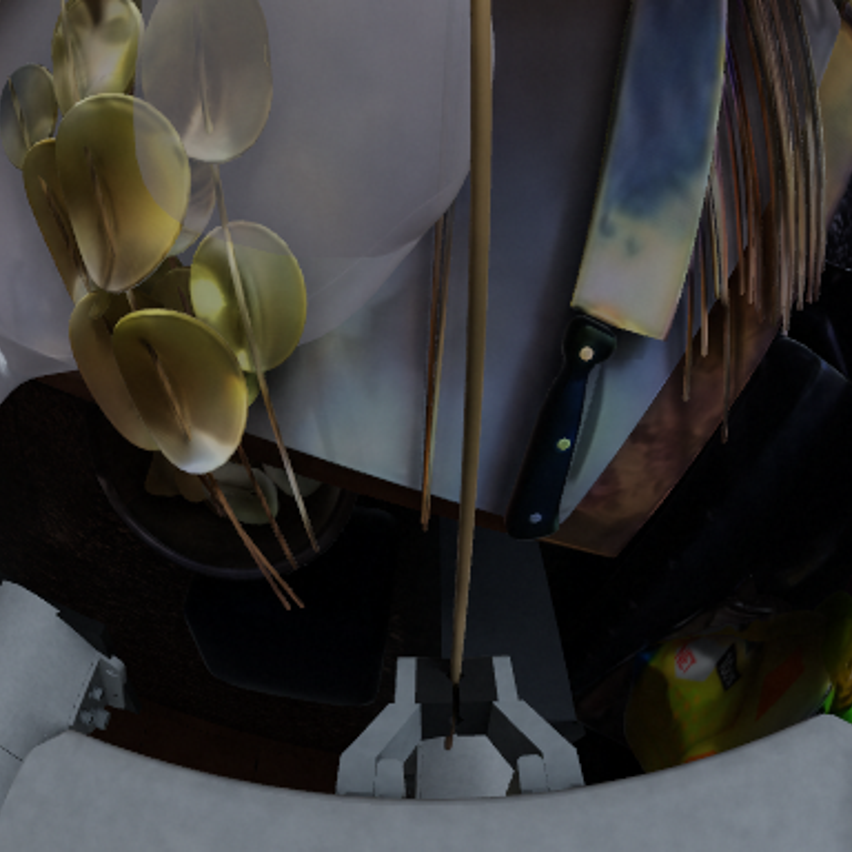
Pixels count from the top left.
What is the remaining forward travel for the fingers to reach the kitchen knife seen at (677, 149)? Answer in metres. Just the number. 0.07
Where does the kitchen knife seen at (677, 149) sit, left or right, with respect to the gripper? right
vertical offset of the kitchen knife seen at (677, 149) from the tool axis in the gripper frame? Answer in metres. up by 0.15
